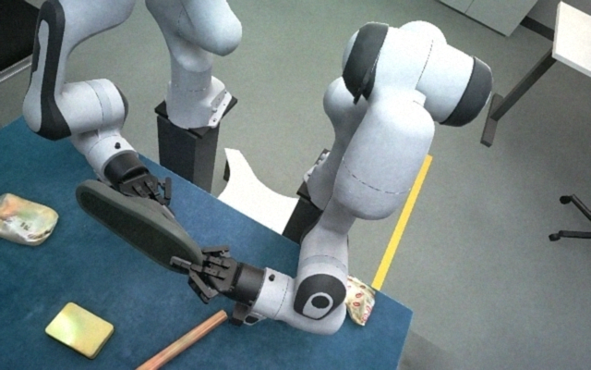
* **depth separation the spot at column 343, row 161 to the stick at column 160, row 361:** 23 cm
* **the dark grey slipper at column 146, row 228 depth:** 71 cm
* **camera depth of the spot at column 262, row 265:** 100 cm
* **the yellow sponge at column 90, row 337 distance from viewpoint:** 79 cm
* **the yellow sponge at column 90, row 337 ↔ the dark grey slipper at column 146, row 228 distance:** 28 cm
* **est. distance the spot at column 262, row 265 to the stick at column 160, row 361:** 32 cm
